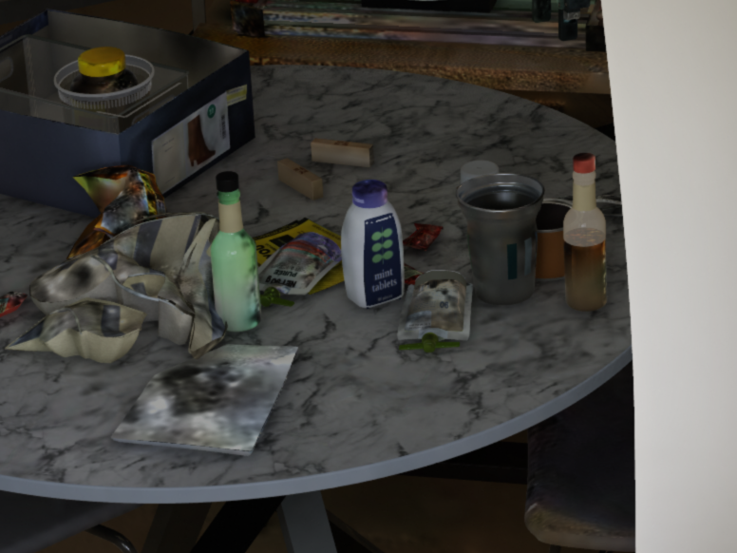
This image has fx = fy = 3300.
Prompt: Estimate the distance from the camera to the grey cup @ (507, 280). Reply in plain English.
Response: In camera coordinates, the grey cup @ (507, 280) has a depth of 3.58 meters.

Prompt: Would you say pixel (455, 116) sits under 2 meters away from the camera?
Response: No

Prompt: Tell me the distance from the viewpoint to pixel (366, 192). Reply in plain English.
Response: From the lens, pixel (366, 192) is about 3.56 meters away.

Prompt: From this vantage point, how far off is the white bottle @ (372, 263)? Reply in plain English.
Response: Looking through the camera, the white bottle @ (372, 263) is about 3.58 meters away.

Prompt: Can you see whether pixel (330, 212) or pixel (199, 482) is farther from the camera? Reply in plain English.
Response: In this photo, of pixel (330, 212) and pixel (199, 482), the more distant one is pixel (330, 212).

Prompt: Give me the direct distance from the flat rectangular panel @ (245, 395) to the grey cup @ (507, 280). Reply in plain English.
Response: The distance of the flat rectangular panel @ (245, 395) from the grey cup @ (507, 280) is about 0.34 meters.

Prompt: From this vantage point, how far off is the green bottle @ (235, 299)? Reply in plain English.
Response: The green bottle @ (235, 299) lies at roughly 3.55 meters from the camera.

